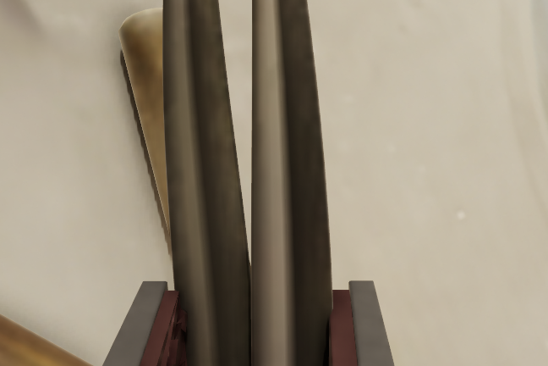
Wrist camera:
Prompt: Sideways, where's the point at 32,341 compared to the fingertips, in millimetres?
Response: Left 59 millimetres

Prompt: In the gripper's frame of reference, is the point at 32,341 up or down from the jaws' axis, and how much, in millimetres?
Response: Down 40 millimetres

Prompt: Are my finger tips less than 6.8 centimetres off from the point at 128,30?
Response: Nope

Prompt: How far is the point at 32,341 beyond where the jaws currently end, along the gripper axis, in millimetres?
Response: 60 millimetres

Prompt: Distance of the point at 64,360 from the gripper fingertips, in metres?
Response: 0.091 metres

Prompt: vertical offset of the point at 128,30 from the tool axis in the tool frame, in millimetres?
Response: Up 21 millimetres

